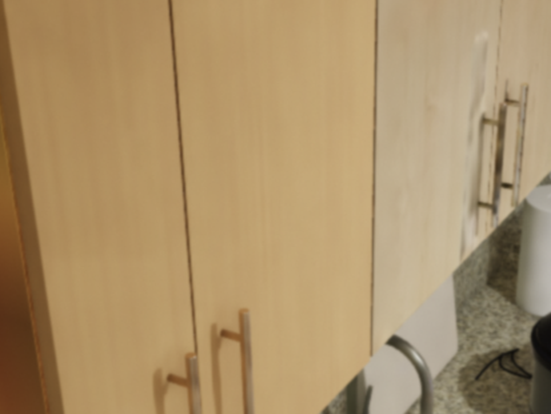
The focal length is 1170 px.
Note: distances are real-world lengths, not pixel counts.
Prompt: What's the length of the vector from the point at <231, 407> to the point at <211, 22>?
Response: about 0.45 m

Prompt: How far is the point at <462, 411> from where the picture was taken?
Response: about 2.51 m

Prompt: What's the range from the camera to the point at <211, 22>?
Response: about 1.14 m

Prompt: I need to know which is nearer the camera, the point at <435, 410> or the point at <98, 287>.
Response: the point at <98, 287>

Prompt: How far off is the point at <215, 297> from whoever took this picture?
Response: about 1.25 m

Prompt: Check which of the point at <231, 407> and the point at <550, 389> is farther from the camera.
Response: the point at <550, 389>

